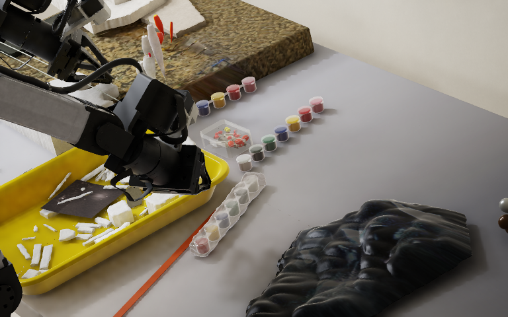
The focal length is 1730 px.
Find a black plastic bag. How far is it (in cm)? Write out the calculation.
Location: (323, 271)
Edges: (246, 314), (465, 215)
Size in the image = √((465 − 246)² + (314 − 215)²) = 240 px
True size ≈ 34.0 cm
Depth = focal length × true size ÷ size in the image = 1730 × 34.0 ÷ 240 = 245.1 cm
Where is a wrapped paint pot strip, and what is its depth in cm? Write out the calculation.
Location: (213, 234)
Edges: (218, 206), (236, 221)
Size in the image = √((236 − 218)² + (221 − 206)²) = 23 px
True size ≈ 3.6 cm
Depth = focal length × true size ÷ size in the image = 1730 × 3.6 ÷ 23 = 270.8 cm
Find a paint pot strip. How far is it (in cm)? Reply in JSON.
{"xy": [272, 146], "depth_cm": 271.4}
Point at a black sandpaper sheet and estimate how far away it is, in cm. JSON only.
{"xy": [88, 208], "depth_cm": 266.6}
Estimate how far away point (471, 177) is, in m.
2.520
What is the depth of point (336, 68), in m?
2.927
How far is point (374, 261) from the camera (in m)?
2.325
